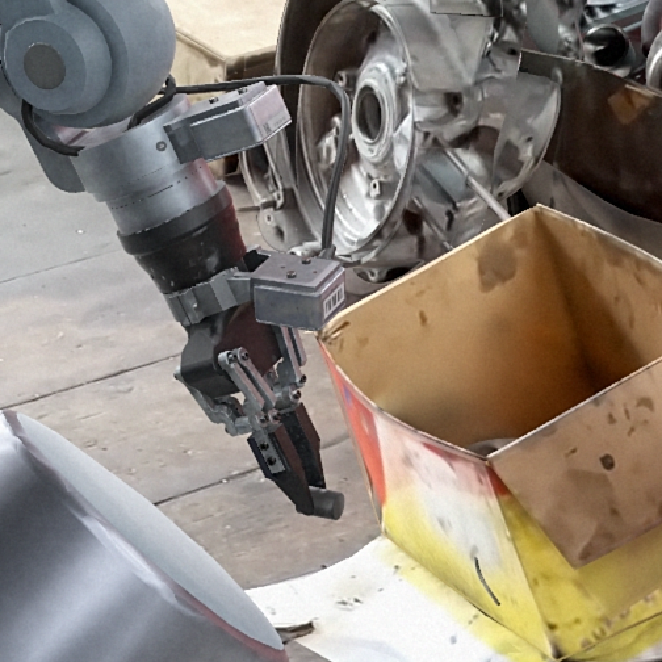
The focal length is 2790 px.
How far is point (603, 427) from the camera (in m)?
1.674
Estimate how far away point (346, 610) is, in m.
1.863
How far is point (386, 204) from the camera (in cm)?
214.4
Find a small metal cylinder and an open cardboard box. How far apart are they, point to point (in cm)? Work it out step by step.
Small metal cylinder: pixel (335, 506), depth ≈ 164.1 cm
Open cardboard box: pixel (620, 392), depth ≈ 167.7 cm
Offset in the image plane ≈ 18.3 cm
Depth offset = 167.7 − 164.1 = 3.6 cm
Straight-line distance = √(offset in the image plane² + depth offset²) = √(18.3² + 3.6²) = 18.7 cm
